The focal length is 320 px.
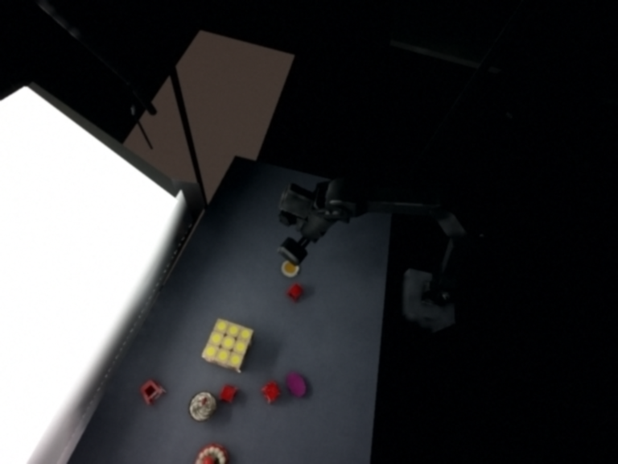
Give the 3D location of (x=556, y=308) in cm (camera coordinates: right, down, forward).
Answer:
(144.0, 44.7, 184.6)

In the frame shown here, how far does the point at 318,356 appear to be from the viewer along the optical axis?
80.9 cm

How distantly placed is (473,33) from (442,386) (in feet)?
6.202

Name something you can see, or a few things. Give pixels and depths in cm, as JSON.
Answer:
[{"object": "purple cylinder", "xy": [294, 381], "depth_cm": 75.7}, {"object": "toy cupcake", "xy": [203, 404], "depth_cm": 66.9}, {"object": "puzzle cube", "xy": [236, 345], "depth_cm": 71.2}, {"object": "red toy stool", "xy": [149, 387], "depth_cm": 71.7}]

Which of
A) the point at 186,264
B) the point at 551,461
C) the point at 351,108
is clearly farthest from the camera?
the point at 351,108

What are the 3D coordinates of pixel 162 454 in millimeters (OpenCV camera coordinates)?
(-308, 469, 669)

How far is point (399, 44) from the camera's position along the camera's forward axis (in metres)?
1.624

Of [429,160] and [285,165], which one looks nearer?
[285,165]

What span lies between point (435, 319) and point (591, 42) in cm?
150.3

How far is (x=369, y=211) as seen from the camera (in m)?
0.621

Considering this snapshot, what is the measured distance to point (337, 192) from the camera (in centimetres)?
60.8

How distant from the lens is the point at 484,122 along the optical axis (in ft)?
5.922

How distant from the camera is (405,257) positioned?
1.861m

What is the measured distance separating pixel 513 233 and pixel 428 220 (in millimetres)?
585

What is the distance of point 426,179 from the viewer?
7.166ft

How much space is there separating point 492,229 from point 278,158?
147.3 centimetres

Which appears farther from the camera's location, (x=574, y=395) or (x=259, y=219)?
(x=574, y=395)

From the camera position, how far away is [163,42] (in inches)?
32.66
